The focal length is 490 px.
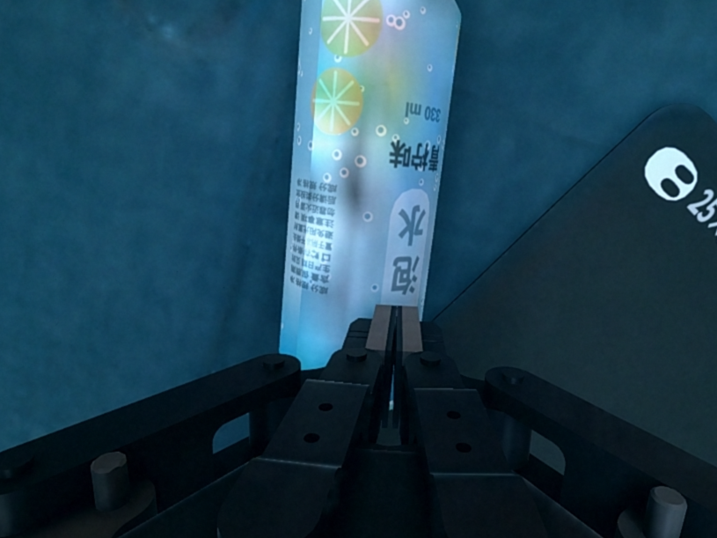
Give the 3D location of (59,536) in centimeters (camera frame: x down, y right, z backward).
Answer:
(3.9, -4.3, -7.4)

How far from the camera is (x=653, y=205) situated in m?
0.200

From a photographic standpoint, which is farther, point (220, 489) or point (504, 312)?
point (504, 312)

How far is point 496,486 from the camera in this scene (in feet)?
0.206

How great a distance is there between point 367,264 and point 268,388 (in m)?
0.069

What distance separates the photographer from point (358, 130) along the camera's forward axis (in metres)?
0.154

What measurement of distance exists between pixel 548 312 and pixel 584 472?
0.137 m

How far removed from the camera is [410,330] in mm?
134

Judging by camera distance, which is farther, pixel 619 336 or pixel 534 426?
pixel 619 336

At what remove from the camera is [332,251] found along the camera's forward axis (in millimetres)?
164

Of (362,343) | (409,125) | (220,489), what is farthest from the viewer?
(409,125)

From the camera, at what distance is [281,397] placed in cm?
10.7

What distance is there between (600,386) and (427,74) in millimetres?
162

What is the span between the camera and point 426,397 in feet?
0.290

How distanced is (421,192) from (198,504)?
119 millimetres

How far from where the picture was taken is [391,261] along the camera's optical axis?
0.540 ft

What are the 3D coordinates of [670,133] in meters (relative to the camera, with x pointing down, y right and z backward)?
(-0.056, 0.128, -0.192)

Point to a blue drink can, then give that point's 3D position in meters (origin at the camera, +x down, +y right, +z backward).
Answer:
[345, 106], at (-0.051, -0.004, -0.153)
